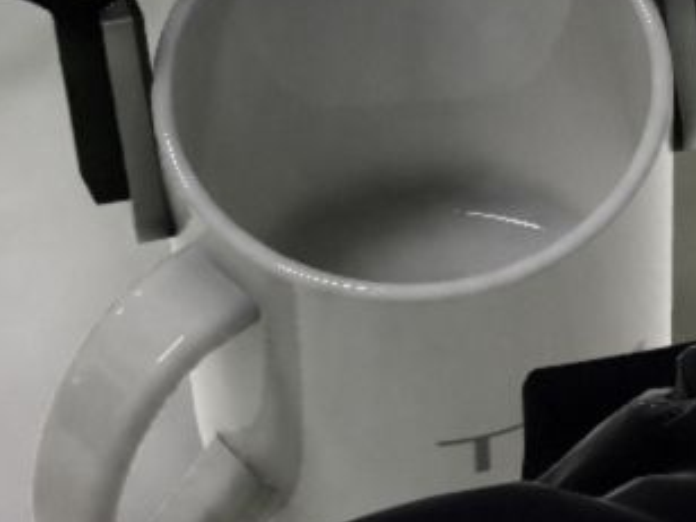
Point (294, 118) sits 86.5 centimeters from the camera.
The photo places point (690, 116) at a depth of 81.2 centimeters.
Point (660, 215) appears at a camera distance of 80.9 centimeters.
The photo places point (491, 5) at a depth of 84.5 centimeters.
The range from the camera to point (353, 16) is 84.9 centimeters.
Measured in 3D, the distance from point (690, 116) to point (294, 118) is 8.2 centimeters.
Looking through the camera, point (132, 1) is about 81.2 centimeters away.
Relative to the camera, point (145, 148) sits at a depth of 80.4 centimeters.
